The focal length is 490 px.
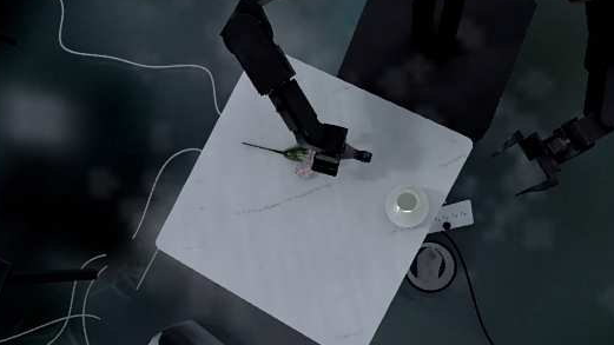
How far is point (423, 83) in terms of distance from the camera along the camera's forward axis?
1886 millimetres

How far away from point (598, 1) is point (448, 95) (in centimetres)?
74.1

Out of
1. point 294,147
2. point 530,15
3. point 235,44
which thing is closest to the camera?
point 235,44

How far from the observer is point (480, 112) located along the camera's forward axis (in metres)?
1.829

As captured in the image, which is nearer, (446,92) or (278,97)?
(278,97)

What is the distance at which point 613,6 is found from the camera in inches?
43.96

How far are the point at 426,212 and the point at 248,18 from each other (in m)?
0.640

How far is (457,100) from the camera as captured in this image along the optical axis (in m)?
1.851

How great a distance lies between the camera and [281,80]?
1069 millimetres

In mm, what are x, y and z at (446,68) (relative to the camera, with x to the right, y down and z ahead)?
(521, -387, 1878)

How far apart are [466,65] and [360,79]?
395 mm

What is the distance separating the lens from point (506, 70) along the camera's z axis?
183.4 centimetres

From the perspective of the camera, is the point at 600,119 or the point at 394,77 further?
the point at 394,77

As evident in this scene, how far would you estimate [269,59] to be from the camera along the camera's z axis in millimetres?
1061

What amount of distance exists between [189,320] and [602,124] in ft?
5.723

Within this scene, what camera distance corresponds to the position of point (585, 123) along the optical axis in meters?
1.083

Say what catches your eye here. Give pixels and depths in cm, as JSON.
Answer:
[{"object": "pink artificial flower bouquet", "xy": [299, 170], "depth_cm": 142.4}, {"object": "vase", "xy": [409, 201], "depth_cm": 135.0}]

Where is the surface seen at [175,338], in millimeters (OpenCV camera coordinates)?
(-515, 648, 1888)
